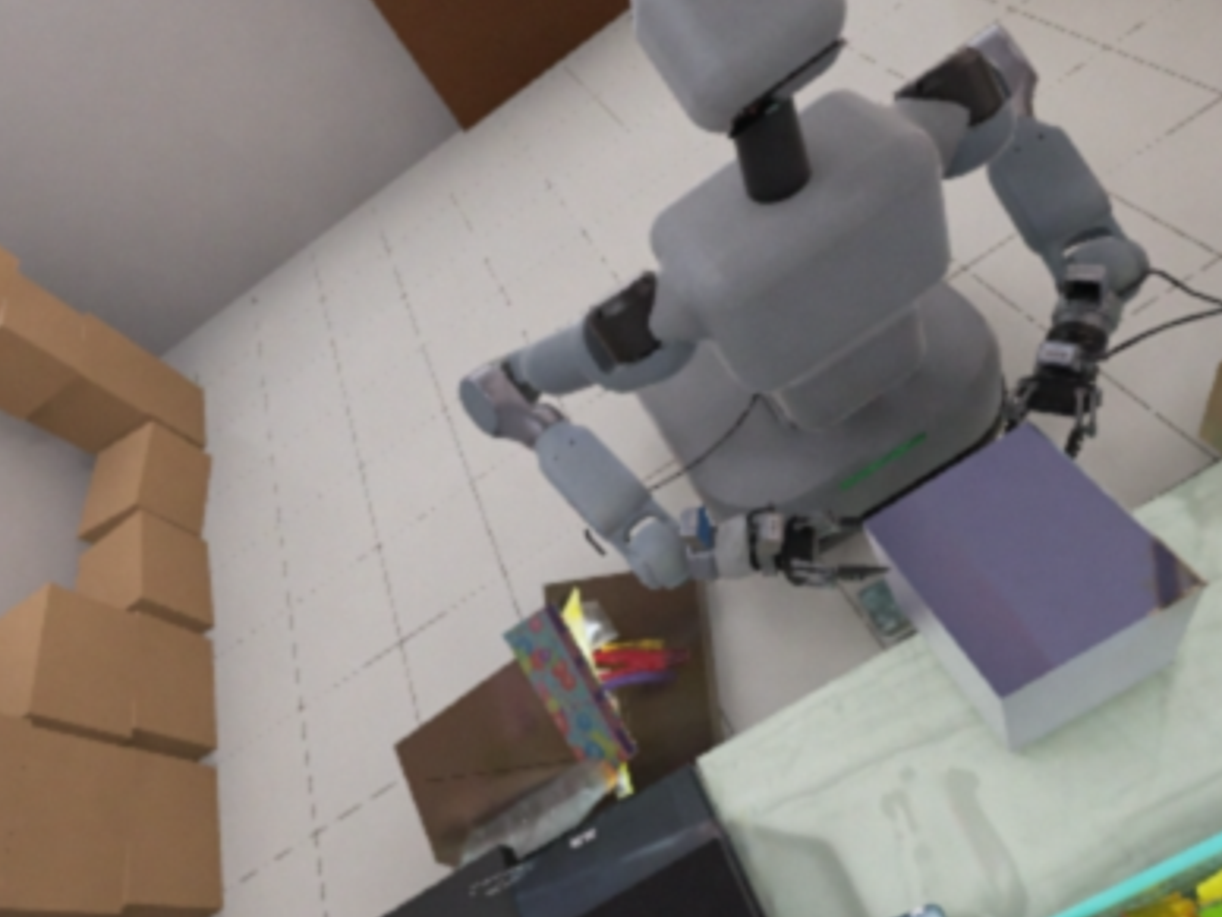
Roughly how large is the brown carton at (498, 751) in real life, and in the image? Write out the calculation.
True span ≈ 29.2 cm
Endpoints: (418, 809), (551, 714)
Span in the image = √((551 − 418)² + (809 − 714)²) = 163 px
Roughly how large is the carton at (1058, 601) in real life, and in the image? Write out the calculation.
True span ≈ 34.0 cm
Endpoints: (969, 457), (1116, 695)
Span in the image = √((1116 − 969)² + (695 − 457)²) = 280 px
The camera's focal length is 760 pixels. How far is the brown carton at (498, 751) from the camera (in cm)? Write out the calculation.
Depth = focal length × true span / span in the image = 760 × 29.2 / 163 = 136.1 cm
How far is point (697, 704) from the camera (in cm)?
133.1
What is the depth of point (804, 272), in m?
0.82
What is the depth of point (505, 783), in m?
1.28
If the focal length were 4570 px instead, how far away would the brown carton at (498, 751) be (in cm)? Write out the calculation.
Depth = focal length × true span / span in the image = 4570 × 29.2 / 163 = 818.7 cm
